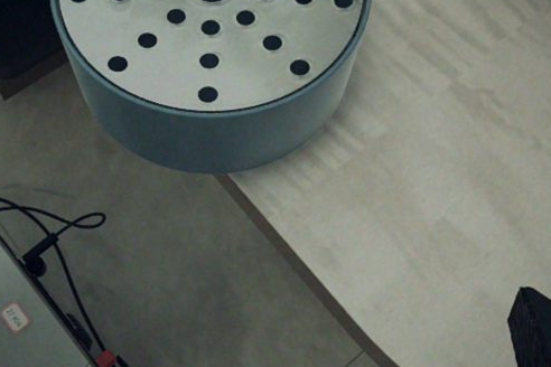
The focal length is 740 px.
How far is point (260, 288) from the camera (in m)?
1.013
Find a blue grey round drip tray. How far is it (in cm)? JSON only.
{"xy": [137, 129], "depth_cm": 26.6}
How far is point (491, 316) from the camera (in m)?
0.267
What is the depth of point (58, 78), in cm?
115.8
